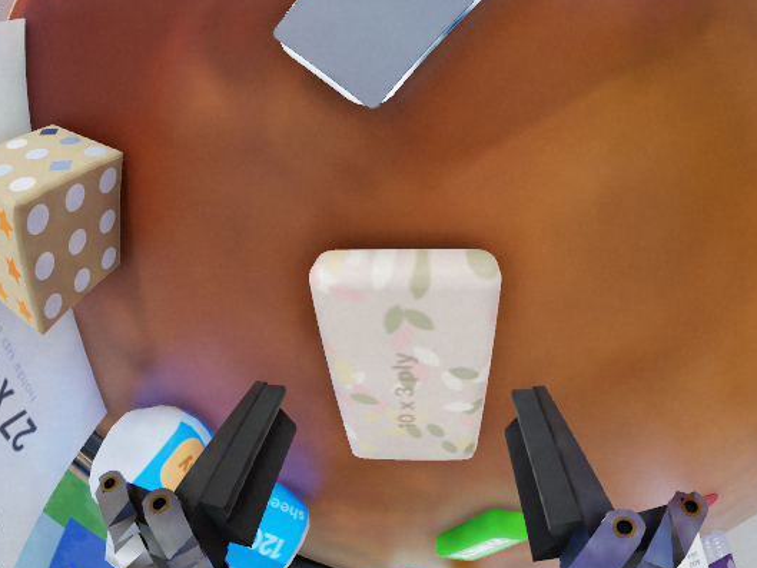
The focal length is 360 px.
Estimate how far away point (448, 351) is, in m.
0.118
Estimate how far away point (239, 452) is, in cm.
8.5
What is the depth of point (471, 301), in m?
0.108
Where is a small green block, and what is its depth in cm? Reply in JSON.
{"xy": [477, 537], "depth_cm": 22.1}
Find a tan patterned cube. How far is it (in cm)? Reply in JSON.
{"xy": [63, 211], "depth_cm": 7.4}
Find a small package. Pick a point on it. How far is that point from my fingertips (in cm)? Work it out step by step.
Where the fingertips would meet: at (399, 389), depth ≈ 13.4 cm
Small package: at (438, 328), depth ≈ 11.3 cm
Forward = object depth - fingertip depth = 11.3 - 13.4 = -2.1 cm
Right of the fingertips ≈ 1.4 cm
Down from the fingertips ≈ -2.6 cm
Total distance = sqrt(forward^2 + right^2 + down^2) = sqrt((-2.1)^2 + 1.4^2 + (-2.6)^2) = 3.6 cm
